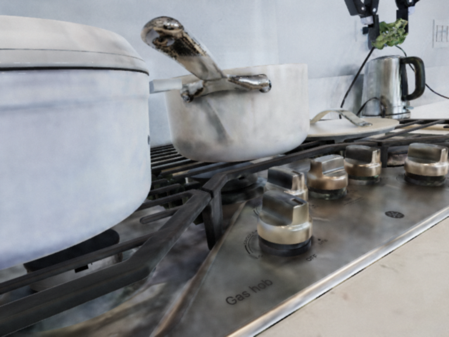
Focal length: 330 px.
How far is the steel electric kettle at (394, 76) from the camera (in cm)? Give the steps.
True size ≈ 17.6 cm
Edge pixels: (392, 115), (396, 55)
Size in pixels = √((396 - 392)² + (115 - 55)²) = 60 px
Depth = focal length × true size / size in pixels = 330 × 17.6 / 60 = 96.8 cm
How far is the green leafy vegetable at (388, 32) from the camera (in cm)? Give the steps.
True size ≈ 3.5 cm
Edge pixels: (387, 23), (392, 46)
Size in pixels = √((392 - 387)² + (46 - 23)²) = 24 px
Depth = focal length × true size / size in pixels = 330 × 3.5 / 24 = 48.1 cm
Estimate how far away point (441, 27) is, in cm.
138.8
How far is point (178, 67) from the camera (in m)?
0.735
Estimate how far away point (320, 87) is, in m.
0.999
